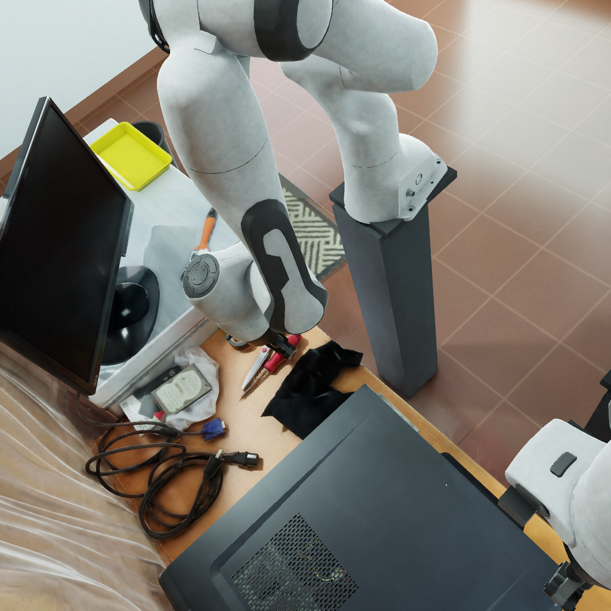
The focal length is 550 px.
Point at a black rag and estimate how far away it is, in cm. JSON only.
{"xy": [316, 401], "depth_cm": 101.7}
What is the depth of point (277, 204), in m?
0.663
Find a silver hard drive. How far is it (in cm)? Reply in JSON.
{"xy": [182, 387], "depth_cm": 109.7}
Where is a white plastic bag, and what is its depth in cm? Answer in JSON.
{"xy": [208, 407], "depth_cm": 108.2}
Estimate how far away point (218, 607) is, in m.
0.733
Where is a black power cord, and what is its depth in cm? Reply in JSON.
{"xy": [214, 475], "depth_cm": 100.2}
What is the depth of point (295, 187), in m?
2.444
